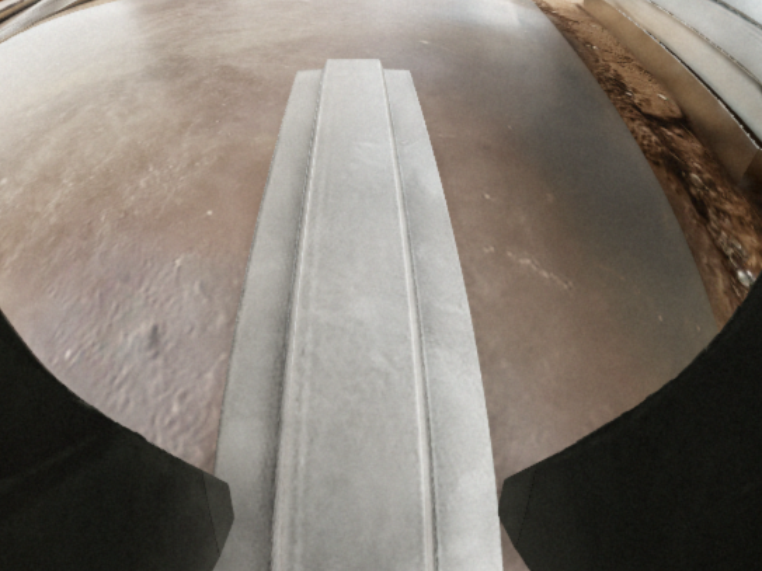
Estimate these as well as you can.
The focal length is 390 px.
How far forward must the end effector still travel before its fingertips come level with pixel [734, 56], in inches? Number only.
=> 4.2
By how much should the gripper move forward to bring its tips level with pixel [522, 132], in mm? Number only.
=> 138
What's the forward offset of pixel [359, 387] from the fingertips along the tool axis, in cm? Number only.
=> 3.1
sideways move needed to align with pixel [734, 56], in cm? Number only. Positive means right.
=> 32.2
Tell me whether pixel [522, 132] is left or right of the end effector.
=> right
